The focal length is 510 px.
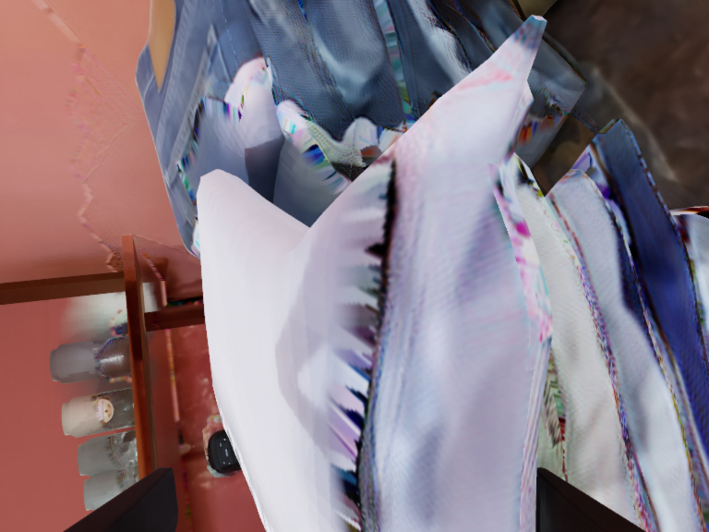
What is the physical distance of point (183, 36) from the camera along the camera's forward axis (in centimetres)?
33.3

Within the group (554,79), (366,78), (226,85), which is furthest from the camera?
(554,79)

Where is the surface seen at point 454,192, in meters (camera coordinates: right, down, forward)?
(0.018, -0.013, 0.089)

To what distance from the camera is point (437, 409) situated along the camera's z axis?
0.094 meters

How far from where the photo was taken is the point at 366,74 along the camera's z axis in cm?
27.0

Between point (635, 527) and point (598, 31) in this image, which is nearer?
point (635, 527)

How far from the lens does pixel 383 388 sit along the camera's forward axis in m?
0.101

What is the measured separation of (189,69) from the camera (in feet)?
1.097

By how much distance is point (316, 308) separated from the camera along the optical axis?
0.110 metres

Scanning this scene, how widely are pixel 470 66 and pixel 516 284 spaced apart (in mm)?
267

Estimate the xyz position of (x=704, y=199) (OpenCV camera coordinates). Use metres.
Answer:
(0.179, -0.034, 0.258)

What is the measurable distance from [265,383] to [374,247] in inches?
2.84

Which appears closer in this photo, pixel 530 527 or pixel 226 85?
pixel 530 527

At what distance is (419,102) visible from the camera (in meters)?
0.309

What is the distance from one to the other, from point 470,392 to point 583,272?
0.110 metres

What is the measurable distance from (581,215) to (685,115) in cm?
14.3

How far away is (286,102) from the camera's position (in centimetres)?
26.8
